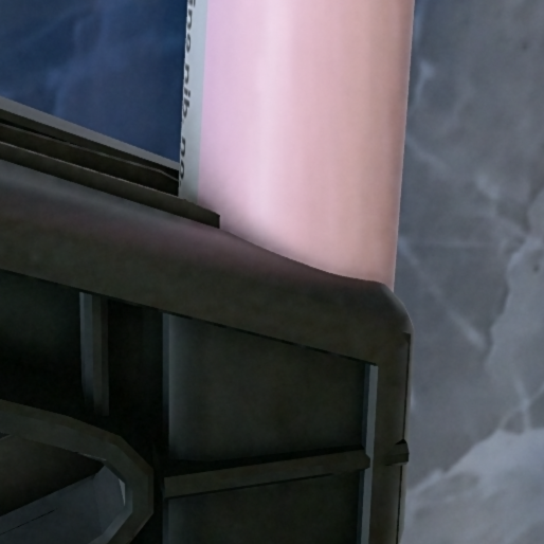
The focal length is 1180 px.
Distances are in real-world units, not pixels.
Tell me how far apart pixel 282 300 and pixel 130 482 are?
11 millimetres

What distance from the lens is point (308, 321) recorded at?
0.056 meters

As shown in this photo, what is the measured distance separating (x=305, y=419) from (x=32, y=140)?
0.074 feet

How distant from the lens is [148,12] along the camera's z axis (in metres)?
0.171

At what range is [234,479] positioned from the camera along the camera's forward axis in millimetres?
57

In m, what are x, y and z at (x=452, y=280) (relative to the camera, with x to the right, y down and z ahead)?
(0.030, 0.001, 0.200)

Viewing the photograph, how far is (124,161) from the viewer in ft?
0.223

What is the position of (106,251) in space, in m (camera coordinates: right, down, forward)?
(-0.007, -0.001, 0.052)

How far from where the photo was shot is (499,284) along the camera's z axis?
201mm

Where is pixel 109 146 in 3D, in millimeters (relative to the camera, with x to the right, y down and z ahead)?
(-10, -7, 69)

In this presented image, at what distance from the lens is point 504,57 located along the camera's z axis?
18.2 centimetres

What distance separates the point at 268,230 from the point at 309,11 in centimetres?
1.1

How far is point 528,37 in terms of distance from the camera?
181 millimetres

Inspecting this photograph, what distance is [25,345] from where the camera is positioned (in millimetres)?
57

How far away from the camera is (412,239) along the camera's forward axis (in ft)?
0.639
